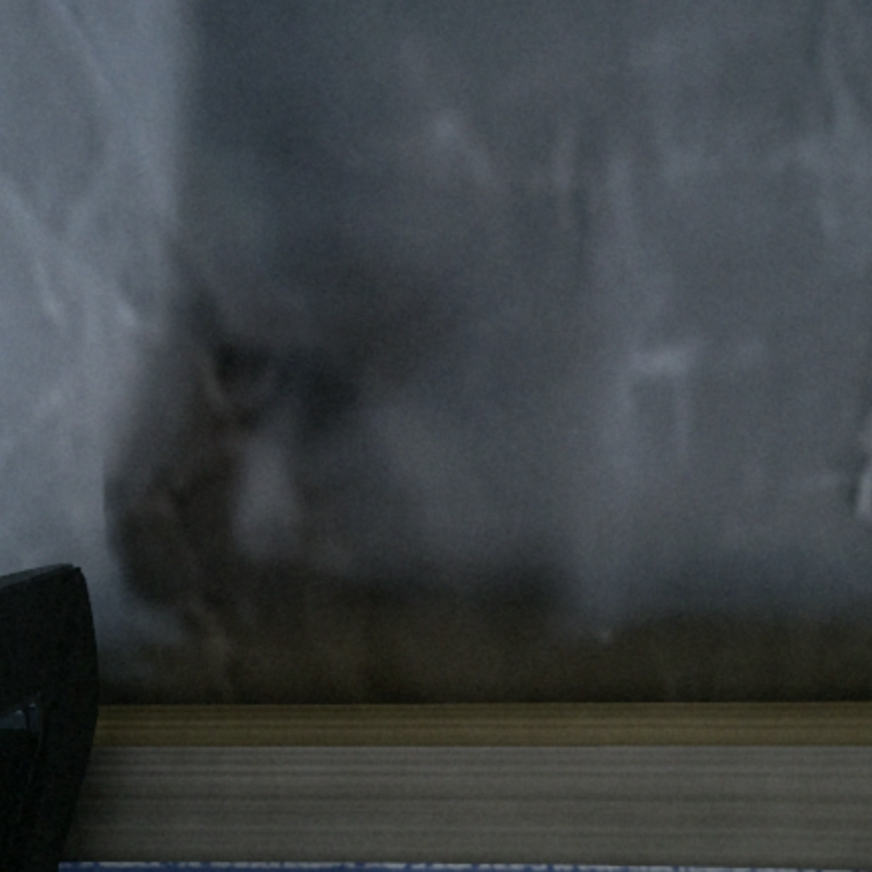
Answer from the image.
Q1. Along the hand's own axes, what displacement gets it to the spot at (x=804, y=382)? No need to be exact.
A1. 2 centimetres right, then 2 centimetres up, then 1 centimetre forward

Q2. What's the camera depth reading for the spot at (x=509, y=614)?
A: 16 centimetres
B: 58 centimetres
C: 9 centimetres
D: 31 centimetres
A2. A

